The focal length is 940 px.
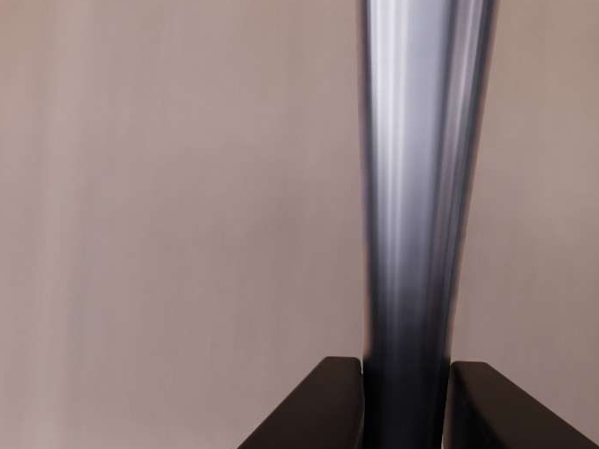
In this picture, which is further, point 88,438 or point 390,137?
point 88,438

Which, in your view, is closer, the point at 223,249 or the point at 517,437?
the point at 517,437

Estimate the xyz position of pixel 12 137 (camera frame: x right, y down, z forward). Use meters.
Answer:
(-0.069, -0.021, 0.229)

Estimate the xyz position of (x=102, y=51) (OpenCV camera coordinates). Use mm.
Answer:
(-46, -41, 223)

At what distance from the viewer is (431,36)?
9.3 centimetres

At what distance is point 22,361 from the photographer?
228 millimetres

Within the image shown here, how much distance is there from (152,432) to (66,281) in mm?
41

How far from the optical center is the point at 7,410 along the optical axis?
0.752ft

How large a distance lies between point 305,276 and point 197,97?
0.158 ft

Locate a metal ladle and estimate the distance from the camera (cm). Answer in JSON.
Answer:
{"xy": [413, 266], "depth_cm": 9.7}

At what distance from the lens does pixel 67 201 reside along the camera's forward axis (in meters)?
0.23

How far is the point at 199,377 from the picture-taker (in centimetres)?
21.7

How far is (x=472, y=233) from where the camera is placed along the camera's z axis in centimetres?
20.2

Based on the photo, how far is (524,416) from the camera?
0.09 metres

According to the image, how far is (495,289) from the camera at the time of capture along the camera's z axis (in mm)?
201

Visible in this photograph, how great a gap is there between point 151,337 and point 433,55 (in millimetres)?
142

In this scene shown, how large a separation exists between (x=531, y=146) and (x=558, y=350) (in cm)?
4.4
